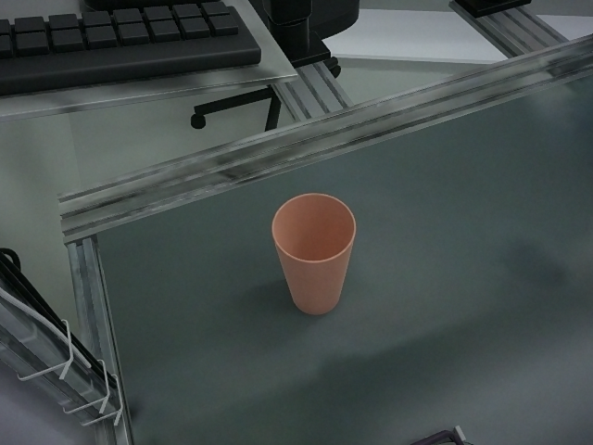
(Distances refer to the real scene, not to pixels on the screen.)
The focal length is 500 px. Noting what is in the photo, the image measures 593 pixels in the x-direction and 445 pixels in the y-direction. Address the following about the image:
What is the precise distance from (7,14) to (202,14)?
0.130m

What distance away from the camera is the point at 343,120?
73.5 cm

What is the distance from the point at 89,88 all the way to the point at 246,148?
0.421 m

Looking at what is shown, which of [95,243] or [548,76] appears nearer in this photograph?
[95,243]

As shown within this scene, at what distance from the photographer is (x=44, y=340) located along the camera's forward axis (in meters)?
0.357

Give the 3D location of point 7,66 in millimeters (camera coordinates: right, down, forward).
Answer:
(-161, -87, 276)

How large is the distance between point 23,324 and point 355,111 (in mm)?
558

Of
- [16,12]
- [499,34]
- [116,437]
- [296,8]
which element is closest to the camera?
[16,12]

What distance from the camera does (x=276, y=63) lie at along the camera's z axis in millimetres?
328

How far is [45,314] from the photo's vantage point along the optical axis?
36.3 cm

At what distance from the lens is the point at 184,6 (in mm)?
328

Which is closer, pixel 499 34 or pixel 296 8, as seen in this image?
pixel 296 8

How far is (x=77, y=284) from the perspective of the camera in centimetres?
58.2

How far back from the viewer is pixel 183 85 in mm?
302

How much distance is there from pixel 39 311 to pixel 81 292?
0.745 ft

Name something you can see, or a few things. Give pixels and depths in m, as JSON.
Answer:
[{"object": "pink tumbler", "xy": [321, 247], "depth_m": 0.536}, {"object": "keyboard", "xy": [65, 40], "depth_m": 0.288}]

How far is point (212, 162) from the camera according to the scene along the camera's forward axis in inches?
27.30

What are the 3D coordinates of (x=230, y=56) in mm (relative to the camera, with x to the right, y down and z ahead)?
(-42, -104, 311)
